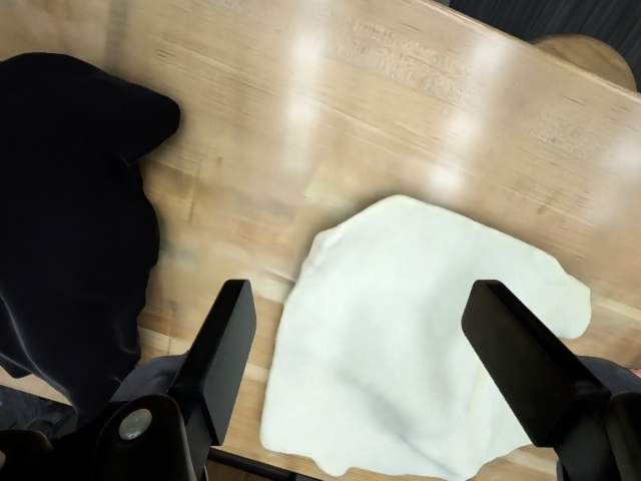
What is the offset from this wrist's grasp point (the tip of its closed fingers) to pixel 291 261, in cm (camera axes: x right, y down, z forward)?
(-4.3, 0.5, 17.9)

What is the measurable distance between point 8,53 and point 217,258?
23.6cm

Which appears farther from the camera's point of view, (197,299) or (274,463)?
(274,463)

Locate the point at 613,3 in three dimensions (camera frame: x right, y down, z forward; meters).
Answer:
(1.022, -0.826, 0.926)

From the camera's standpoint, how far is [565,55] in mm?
442

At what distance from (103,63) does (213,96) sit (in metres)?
0.092

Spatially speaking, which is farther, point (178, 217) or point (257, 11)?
point (178, 217)

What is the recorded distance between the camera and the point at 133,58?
21.3 cm

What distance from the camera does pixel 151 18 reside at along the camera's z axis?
0.202m

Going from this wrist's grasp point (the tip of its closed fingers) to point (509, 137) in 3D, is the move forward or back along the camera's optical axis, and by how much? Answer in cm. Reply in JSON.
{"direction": "forward", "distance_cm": 12.0}

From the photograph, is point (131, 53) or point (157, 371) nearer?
point (157, 371)

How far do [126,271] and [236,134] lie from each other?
0.166 meters

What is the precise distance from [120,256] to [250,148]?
0.152 meters

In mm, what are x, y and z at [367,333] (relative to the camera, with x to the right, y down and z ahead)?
(47, 94, 268)

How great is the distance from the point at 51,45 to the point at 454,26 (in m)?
0.314

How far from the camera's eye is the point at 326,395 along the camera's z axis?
31.5cm

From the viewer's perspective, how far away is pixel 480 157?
0.223 m

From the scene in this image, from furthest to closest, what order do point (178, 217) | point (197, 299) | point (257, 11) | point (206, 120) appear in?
1. point (197, 299)
2. point (178, 217)
3. point (206, 120)
4. point (257, 11)

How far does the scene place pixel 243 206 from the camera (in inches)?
10.07

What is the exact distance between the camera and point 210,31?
0.664ft

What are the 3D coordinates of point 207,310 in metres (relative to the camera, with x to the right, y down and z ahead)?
(-0.131, 0.081, 0.309)

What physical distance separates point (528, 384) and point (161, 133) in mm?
264

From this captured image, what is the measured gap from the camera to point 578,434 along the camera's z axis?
0.052m

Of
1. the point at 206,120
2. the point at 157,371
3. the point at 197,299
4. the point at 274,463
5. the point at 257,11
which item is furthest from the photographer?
the point at 274,463

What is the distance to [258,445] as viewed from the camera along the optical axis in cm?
40.6

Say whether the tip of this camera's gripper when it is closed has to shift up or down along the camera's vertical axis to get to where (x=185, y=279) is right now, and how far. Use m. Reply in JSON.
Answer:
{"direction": "down", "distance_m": 0.026}

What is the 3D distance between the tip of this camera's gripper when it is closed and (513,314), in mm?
46
